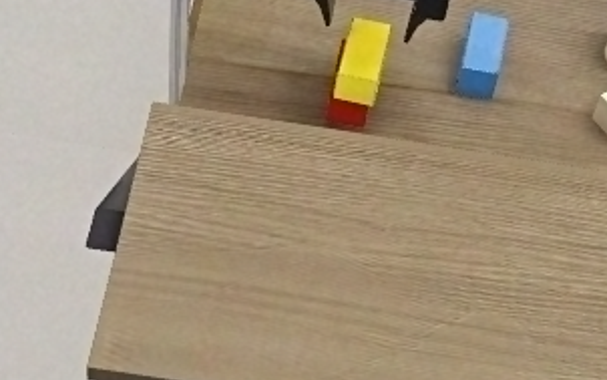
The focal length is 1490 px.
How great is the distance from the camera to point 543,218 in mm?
935

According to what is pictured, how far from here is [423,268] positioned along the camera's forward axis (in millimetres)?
904

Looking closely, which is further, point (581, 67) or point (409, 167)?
point (581, 67)

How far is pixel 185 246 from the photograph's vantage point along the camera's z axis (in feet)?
2.950

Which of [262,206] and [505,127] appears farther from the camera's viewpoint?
[505,127]

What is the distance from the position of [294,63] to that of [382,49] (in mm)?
91

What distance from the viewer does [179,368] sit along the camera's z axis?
0.848 m

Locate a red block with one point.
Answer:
(354, 113)

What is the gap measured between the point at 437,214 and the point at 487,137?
0.229m

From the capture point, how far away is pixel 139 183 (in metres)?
0.924

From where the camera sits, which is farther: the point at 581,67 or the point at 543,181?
the point at 581,67

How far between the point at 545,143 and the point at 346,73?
0.171 metres

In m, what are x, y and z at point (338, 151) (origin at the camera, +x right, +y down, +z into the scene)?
(0.022, -0.024, 0.953)

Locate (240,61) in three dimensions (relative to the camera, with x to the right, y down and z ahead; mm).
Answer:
(-49, -100, 1170)

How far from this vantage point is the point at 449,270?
35.63 inches

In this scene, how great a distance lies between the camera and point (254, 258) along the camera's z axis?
89.8 cm

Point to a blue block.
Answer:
(475,81)

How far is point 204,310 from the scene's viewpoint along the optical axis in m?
0.873

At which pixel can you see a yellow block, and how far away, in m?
[368,39], 1.116 m

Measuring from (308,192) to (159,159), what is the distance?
3.75 inches
